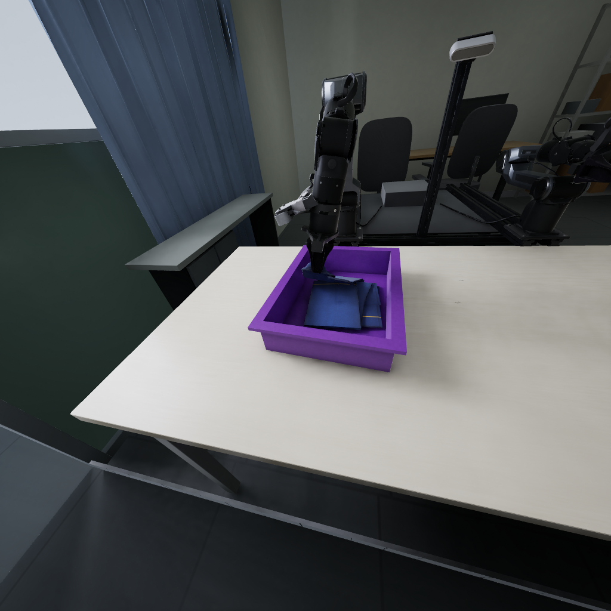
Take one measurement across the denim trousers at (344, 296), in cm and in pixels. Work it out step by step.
Physical size ≈ 16.8 cm
Endpoints: (310, 294), (379, 299)
Size in pixels = √((379 − 310)² + (299 − 294)²) = 69 px
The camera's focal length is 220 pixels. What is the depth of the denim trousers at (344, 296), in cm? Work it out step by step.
Distance from the camera = focal length × physical size ÷ size in pixels = 220 × 16.8 ÷ 69 = 53.6 cm
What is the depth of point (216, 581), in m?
0.702
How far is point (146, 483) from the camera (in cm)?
92.6
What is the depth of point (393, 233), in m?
0.874
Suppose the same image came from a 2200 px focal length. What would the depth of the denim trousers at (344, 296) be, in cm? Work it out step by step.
Distance from the camera = focal length × physical size ÷ size in pixels = 2200 × 16.8 ÷ 69 = 535.7 cm
